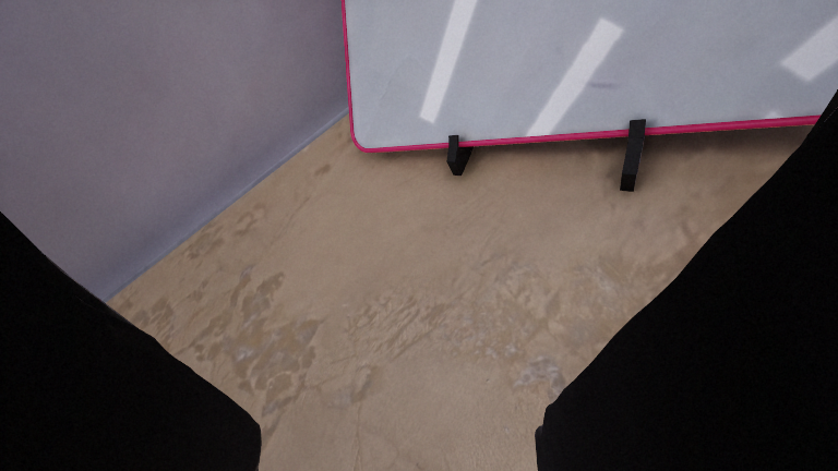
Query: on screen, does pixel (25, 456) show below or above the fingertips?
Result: below
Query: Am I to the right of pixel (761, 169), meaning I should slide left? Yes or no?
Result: no
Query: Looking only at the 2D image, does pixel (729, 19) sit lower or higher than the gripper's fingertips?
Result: higher
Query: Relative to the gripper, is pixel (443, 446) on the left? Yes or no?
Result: no
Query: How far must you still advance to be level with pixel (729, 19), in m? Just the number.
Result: 0.136
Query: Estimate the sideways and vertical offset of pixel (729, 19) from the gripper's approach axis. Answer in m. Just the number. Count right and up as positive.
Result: 0.204, 0.183
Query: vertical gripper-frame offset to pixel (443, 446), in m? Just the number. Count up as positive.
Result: -0.102
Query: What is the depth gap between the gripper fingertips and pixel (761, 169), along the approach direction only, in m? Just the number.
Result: 0.164
